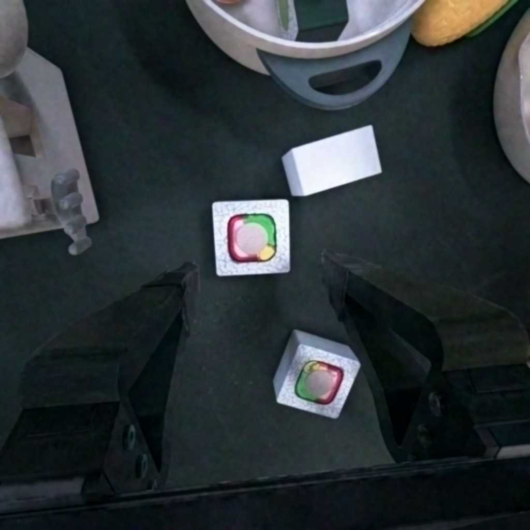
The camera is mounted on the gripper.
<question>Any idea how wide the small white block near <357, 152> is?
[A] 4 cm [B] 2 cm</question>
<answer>B</answer>
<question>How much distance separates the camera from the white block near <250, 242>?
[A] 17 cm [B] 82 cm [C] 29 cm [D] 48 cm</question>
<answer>A</answer>
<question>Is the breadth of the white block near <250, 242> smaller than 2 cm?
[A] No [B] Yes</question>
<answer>A</answer>
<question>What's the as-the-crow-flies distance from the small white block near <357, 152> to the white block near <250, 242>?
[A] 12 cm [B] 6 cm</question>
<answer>B</answer>
